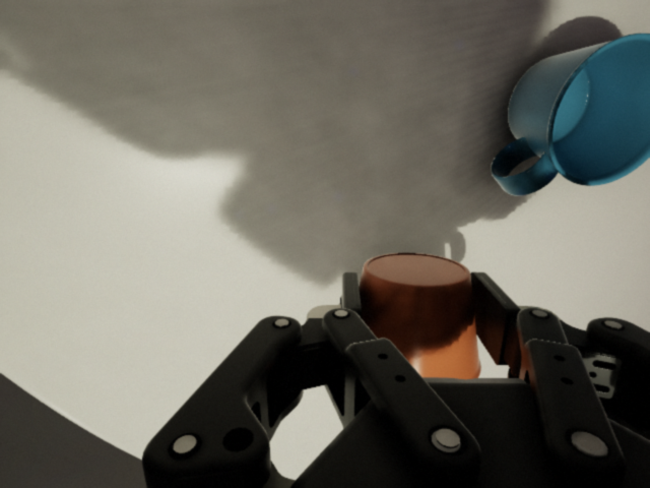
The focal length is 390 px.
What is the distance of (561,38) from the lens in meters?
0.179

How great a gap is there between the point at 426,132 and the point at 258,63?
84 millimetres

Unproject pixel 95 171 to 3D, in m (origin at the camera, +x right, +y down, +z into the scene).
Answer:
(-0.101, -0.032, 0.171)

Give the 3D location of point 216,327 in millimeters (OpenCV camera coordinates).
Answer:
(-61, 47, 218)

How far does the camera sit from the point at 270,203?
19.1 centimetres

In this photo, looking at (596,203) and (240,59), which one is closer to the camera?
(240,59)

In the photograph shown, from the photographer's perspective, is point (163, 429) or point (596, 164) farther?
point (596, 164)

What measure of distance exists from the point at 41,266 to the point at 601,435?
0.726 ft

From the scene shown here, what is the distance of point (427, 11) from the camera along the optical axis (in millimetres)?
164

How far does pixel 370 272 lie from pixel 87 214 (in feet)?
0.435

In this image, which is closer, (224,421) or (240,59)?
(224,421)

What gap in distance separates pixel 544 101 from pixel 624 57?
4.3cm

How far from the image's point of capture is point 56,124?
16.0 centimetres

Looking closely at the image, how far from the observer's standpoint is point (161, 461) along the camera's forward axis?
0.071 meters

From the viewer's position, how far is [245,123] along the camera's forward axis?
0.565 ft

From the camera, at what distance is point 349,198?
19.7 centimetres

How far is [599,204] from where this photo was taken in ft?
0.738
